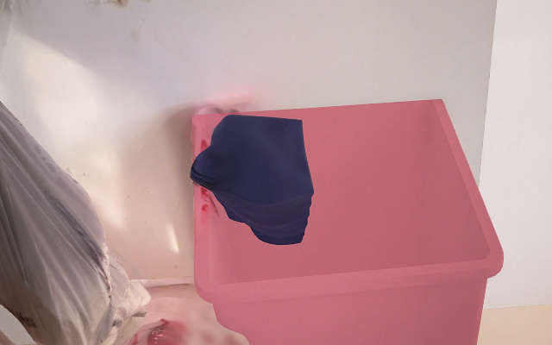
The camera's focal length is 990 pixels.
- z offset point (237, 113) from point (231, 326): 19.7 cm
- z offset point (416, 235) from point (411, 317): 31.9 cm
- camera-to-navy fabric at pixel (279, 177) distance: 111.8 cm
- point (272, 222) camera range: 121.8 cm
